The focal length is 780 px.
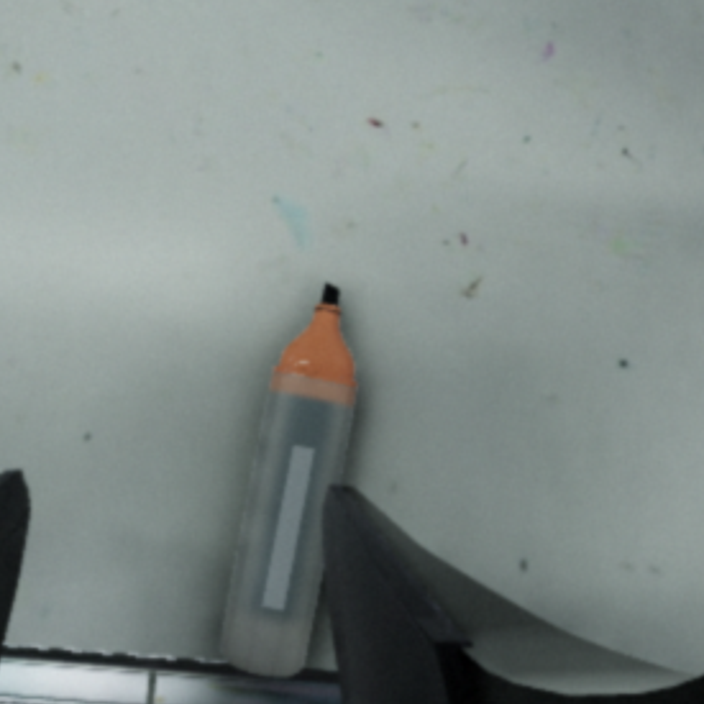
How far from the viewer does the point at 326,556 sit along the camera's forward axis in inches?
5.84

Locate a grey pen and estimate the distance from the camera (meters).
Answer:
(264,587), 0.200 meters

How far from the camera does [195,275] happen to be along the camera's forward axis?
0.731ft

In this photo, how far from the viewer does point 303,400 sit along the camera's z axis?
0.680 ft

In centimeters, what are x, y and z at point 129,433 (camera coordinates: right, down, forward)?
(-6.4, 2.3, 21.4)

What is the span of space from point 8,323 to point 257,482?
8.4 cm

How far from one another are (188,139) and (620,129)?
130 mm

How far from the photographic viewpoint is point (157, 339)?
8.61 inches

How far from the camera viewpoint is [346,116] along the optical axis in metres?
0.236

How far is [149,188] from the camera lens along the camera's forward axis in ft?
0.736

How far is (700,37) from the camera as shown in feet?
0.841

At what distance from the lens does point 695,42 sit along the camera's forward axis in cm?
25.6

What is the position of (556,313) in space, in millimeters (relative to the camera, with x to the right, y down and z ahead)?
(57, -11, 238)
